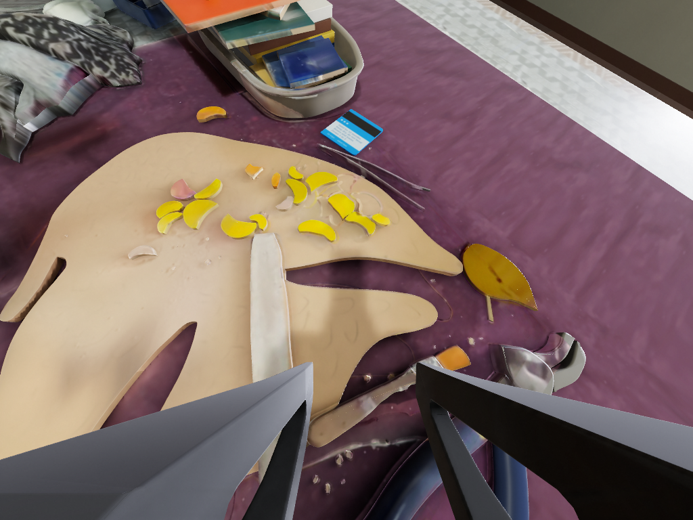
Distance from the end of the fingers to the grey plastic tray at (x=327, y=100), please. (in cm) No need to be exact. Roughly 27 centimetres
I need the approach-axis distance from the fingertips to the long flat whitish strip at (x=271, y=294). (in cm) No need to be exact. Roughly 8 centimetres
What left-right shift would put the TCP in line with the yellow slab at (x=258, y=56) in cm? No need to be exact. Left by 10 centimetres
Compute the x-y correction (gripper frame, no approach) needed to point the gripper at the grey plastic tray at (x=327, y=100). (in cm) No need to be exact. Left by 3 centimetres / up by 21 centimetres
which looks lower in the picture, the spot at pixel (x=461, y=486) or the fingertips The spot at pixel (x=461, y=486)
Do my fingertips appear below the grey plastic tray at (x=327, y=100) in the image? Yes
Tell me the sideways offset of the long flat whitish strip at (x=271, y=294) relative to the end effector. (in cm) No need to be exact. Left by 6 centimetres
